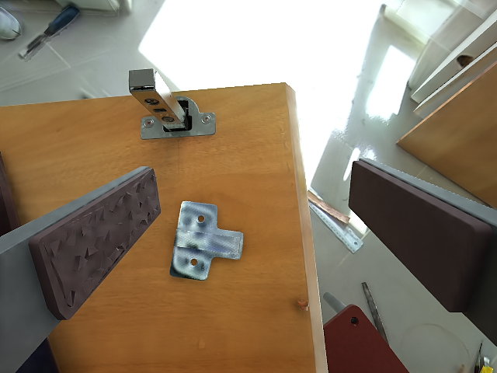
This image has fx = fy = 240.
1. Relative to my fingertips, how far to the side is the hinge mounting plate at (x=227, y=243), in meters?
Left: 0.019 m.
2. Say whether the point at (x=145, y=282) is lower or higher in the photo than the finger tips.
Lower.
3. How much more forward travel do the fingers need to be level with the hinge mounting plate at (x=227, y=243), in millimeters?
60 mm.
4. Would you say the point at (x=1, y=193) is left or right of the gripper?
Left.
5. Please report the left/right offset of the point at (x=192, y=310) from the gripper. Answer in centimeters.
Left: 4.3 cm.
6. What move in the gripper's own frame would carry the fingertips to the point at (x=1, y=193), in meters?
Left: 0.194 m, down: 0.033 m, forward: 0.078 m.
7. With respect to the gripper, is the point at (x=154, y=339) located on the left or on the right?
Left.
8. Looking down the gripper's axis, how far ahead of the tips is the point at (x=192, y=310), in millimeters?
43 mm.
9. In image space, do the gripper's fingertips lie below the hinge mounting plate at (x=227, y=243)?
No.
